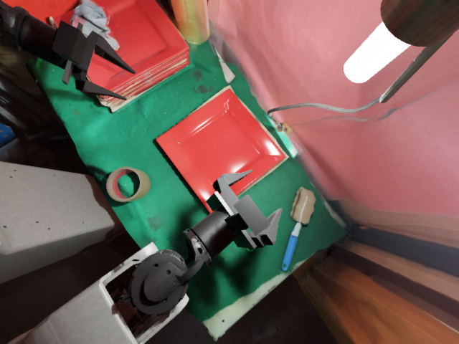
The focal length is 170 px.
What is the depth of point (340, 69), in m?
0.28
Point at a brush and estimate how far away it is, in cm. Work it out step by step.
Location: (302, 201)
Edge pixels: (281, 269), (308, 189)
Apparent size = √((308 − 281)² + (269 − 189)²) = 84 px
Physical size ≈ 22.1 cm
Distance = focal length × physical size / apparent size = 170 × 22.1 / 84 = 44.7 cm
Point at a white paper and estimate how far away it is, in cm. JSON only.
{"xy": [229, 78], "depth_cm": 51.4}
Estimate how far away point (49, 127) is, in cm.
131.5
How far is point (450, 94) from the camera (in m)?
0.19
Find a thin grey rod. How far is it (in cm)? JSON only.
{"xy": [394, 87], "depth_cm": 12.2}
